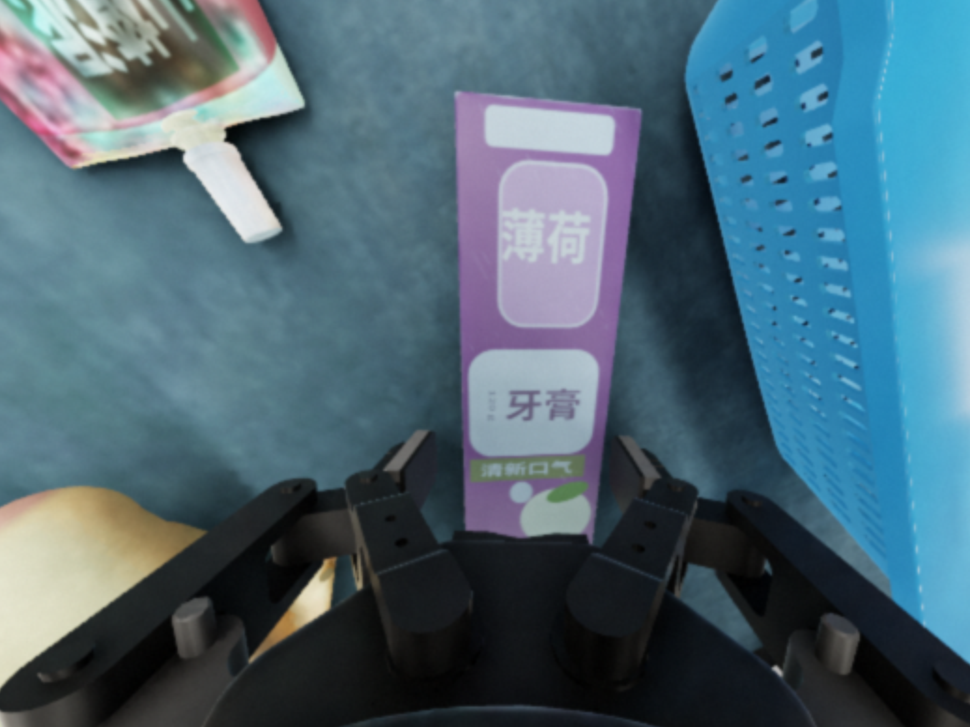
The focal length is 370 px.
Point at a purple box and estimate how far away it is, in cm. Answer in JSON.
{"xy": [526, 473], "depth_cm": 14.4}
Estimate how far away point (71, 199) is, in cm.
12.5
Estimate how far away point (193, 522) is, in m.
0.170
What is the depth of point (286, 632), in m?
0.146
